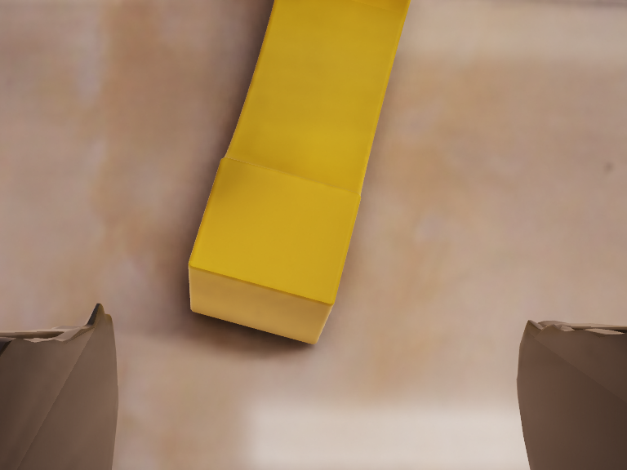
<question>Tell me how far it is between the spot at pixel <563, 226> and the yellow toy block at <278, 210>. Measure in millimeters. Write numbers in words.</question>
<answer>sixty-two millimetres</answer>
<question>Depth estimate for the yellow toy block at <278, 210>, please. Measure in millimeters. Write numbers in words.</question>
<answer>one hundred fifty-four millimetres</answer>
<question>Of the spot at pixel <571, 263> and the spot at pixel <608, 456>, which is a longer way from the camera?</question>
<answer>the spot at pixel <571, 263></answer>
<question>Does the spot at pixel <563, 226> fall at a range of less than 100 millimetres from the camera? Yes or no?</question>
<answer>no</answer>
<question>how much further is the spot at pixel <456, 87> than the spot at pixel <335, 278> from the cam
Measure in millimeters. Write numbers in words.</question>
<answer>forty-four millimetres</answer>
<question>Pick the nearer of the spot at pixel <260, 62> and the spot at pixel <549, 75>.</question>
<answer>the spot at pixel <260, 62></answer>
